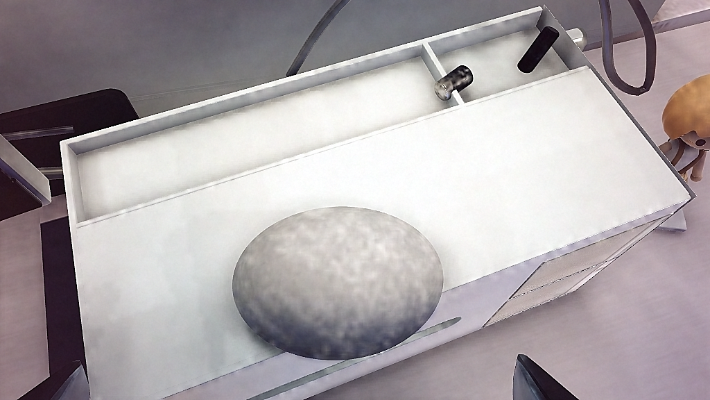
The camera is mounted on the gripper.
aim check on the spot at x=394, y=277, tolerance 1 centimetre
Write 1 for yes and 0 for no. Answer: 0
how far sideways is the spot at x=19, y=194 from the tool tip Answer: 7.0 centimetres left
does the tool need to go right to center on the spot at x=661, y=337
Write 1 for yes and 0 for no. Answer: 1
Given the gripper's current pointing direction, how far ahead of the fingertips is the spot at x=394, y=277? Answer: roughly 4.0 centimetres
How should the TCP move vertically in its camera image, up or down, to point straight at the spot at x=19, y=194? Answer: up
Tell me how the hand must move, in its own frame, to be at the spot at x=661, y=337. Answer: 19.2 centimetres right; 12.1 centimetres down; 14.4 centimetres forward
